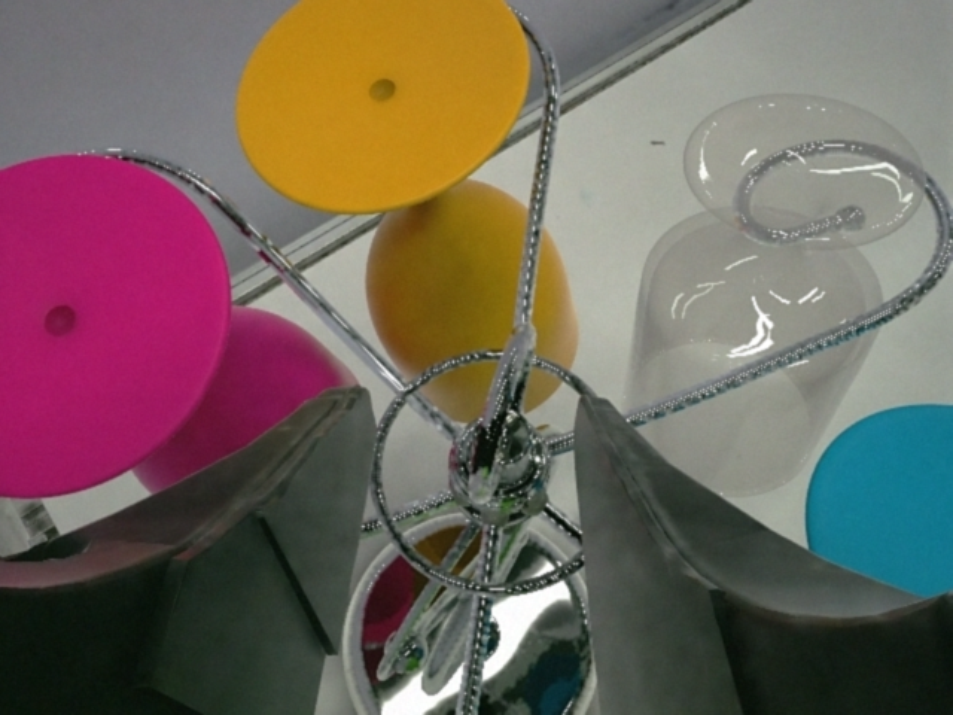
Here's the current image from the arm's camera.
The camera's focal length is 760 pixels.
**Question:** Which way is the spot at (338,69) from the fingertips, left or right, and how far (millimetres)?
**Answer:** 38 mm to the left

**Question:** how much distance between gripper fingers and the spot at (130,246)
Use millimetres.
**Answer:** 84 mm

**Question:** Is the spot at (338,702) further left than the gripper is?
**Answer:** yes

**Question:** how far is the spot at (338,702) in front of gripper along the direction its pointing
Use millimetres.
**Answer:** 16 mm

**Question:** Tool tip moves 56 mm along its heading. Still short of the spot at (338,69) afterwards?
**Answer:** yes

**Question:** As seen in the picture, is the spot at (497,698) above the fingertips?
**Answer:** no

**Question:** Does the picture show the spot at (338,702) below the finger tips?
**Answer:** yes

